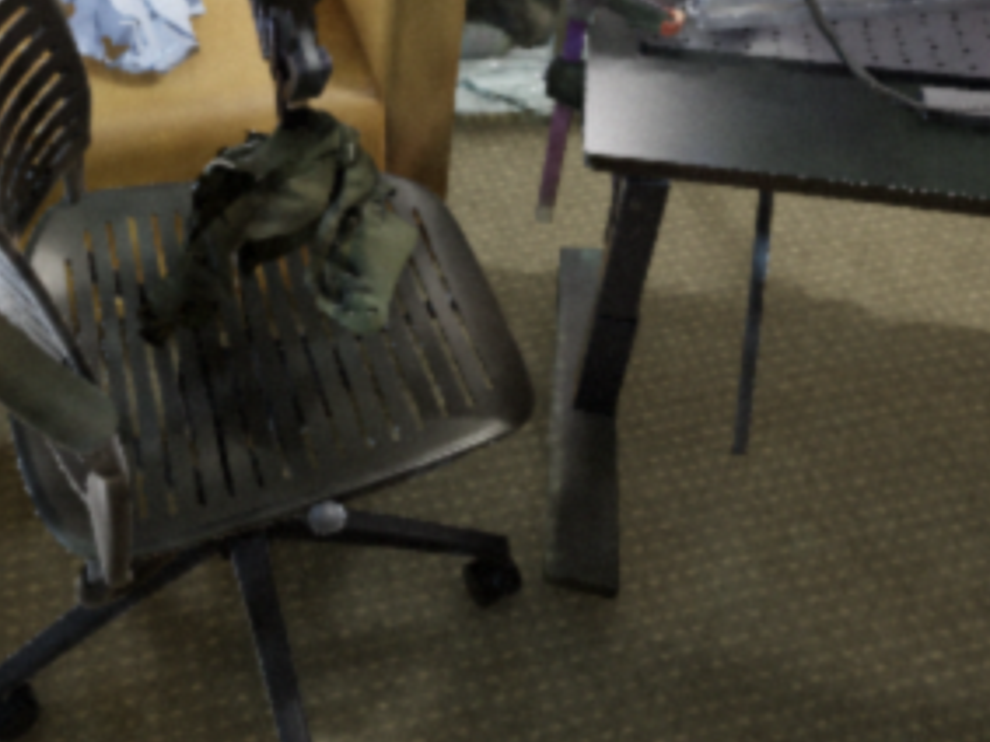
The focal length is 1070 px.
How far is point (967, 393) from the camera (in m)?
1.59
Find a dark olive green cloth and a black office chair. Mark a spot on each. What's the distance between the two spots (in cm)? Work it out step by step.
Dark olive green cloth: pixel (348, 271), depth: about 91.9 cm
Black office chair: pixel (82, 425), depth: about 67.4 cm
Offset across the image: about 19.5 cm
Depth offset = 91.9 - 67.4 = 24.5 cm
Straight-line distance = sqrt(offset across the image^2 + depth offset^2) = sqrt(19.5^2 + 24.5^2) = 31.3 cm
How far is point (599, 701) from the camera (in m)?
1.26
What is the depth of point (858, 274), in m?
1.77
